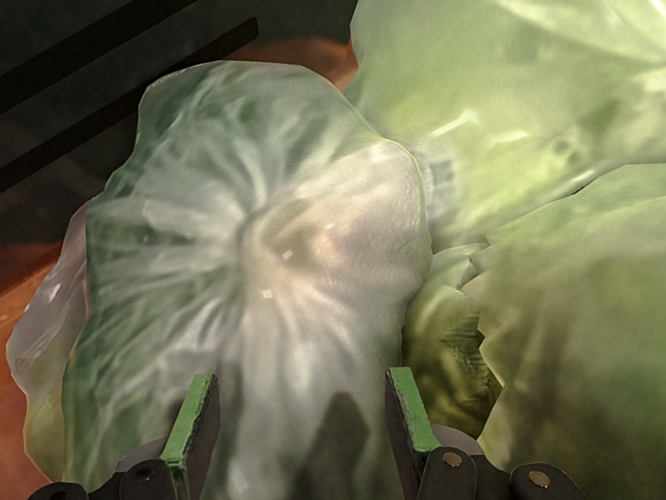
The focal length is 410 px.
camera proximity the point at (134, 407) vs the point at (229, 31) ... the point at (134, 407)
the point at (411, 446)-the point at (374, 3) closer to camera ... the point at (411, 446)
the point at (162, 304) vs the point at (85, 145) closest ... the point at (162, 304)
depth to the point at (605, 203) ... 0.180 m
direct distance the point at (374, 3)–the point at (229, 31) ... 0.095 m
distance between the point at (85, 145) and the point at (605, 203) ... 0.300 m
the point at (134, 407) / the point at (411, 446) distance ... 0.110 m
